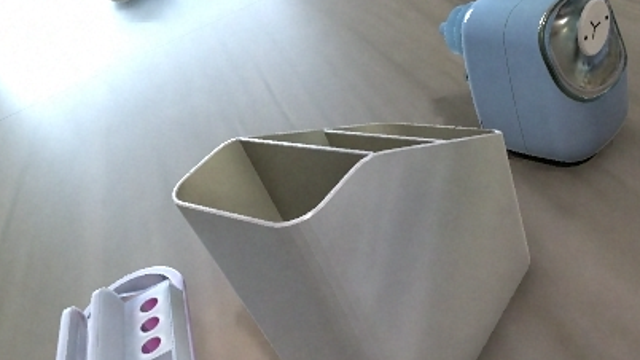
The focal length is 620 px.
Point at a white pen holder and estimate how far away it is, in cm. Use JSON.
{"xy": [293, 233], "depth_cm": 16.8}
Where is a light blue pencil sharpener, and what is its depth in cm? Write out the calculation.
Position in the image: (561, 46)
Endpoints: (474, 103), (621, 36)
Span in pixels = √((621 − 474)² + (103 − 36)²) = 162 px
Real span ≈ 8.0 cm
Depth = focal length × real span / span in pixels = 620 × 8.0 / 162 = 30.6 cm
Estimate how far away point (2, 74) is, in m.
0.92
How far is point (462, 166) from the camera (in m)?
0.22
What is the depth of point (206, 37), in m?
0.73
